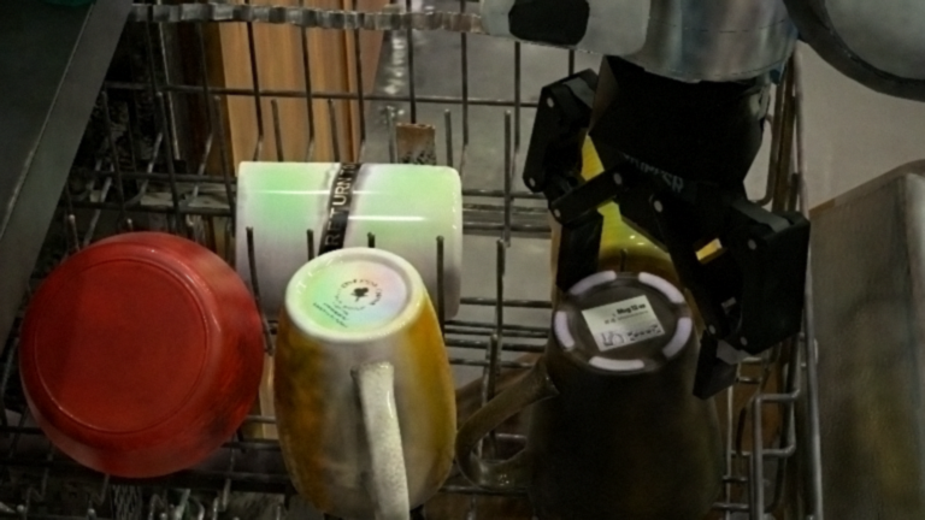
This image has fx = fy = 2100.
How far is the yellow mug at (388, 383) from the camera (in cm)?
98.5
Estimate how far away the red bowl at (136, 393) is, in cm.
99.5
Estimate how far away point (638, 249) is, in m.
1.030
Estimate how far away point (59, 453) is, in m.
1.083
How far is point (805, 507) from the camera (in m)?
1.121
